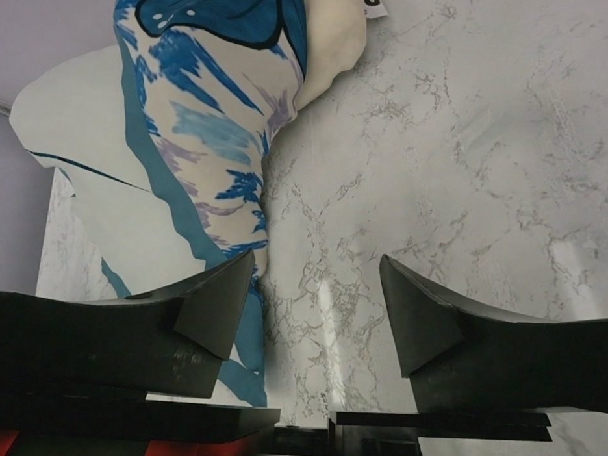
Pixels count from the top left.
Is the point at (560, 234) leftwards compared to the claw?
no
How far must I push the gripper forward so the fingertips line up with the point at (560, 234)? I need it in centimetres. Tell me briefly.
Depth-wise, along the approach, the point at (560, 234) lies in front of the fingers by 3.9cm.
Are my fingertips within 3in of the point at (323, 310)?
no
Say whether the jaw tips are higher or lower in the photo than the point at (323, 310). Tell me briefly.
In the photo, the jaw tips appear higher than the point at (323, 310).
